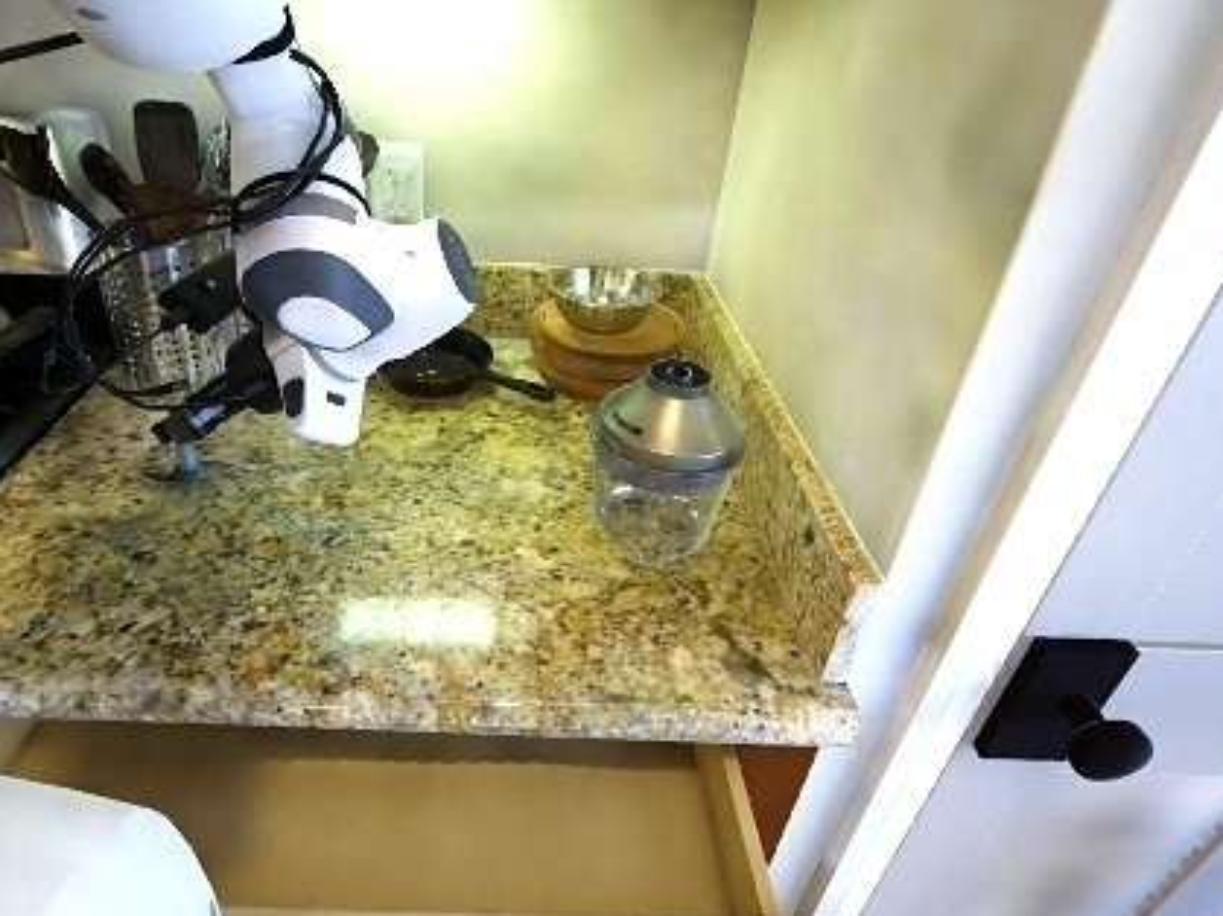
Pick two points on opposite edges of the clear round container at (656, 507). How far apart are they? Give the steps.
Physical size: about 10.9 cm
Edges: (593, 494), (714, 519)
Size in the image = sqrt((714 - 593)^2 + (519 - 494)^2) = 124 px
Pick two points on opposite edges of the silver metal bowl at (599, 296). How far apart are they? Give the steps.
Physical size: about 11.0 cm
Edges: (557, 301), (653, 301)
Size in the image = 653 - 557 = 96 px
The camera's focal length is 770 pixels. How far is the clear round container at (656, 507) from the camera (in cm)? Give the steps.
Distance = focal length * physical size / size in the image = 770 * 10.9 / 124 = 67.7 cm
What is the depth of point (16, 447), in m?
0.80
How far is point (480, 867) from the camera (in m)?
0.60
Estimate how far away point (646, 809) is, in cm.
65.1
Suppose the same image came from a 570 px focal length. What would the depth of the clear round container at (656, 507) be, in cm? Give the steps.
Distance = focal length * physical size / size in the image = 570 * 10.9 / 124 = 50.1 cm
